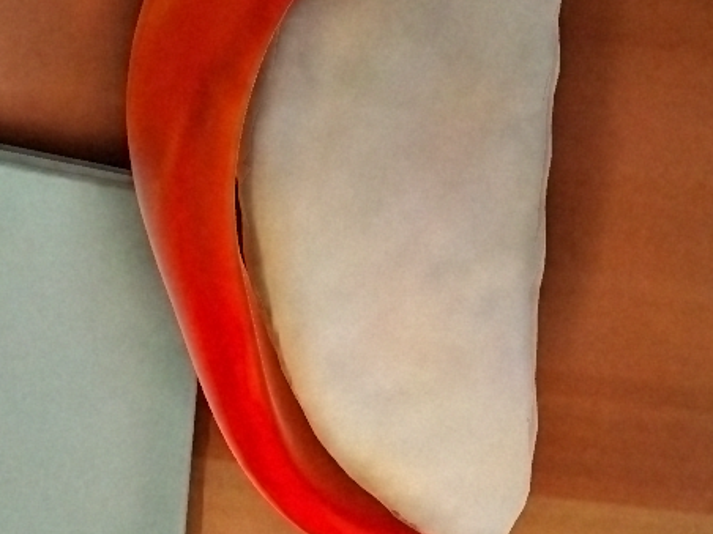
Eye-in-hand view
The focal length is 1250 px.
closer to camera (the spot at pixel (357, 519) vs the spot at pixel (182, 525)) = the spot at pixel (357, 519)
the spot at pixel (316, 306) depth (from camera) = 0.091 m
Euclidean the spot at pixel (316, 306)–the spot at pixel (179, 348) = 0.027 m
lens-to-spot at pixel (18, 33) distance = 0.107 m
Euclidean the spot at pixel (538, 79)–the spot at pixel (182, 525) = 0.060 m
